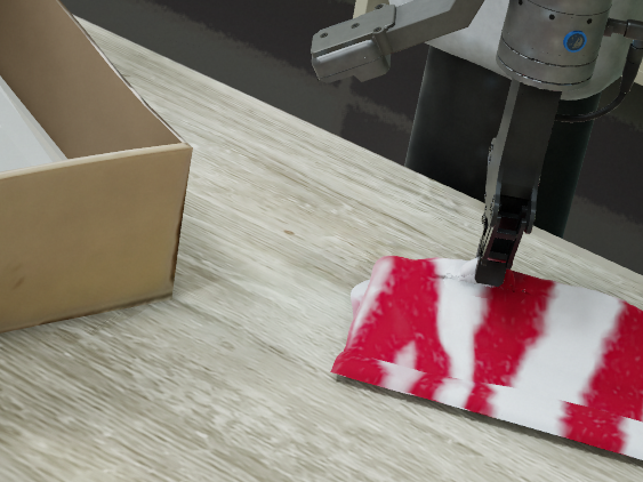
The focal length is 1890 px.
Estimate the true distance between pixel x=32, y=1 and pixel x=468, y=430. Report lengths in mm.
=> Around 431 mm
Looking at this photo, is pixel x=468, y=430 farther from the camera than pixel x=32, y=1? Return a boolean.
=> False
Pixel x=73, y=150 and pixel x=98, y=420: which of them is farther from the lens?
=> Pixel x=73, y=150
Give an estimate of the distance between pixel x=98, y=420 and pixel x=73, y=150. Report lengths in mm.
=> Around 262 mm
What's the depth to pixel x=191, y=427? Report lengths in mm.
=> Around 1071 mm
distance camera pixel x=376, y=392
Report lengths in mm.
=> Around 1127 mm
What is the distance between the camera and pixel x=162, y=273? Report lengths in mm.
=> Around 1158 mm
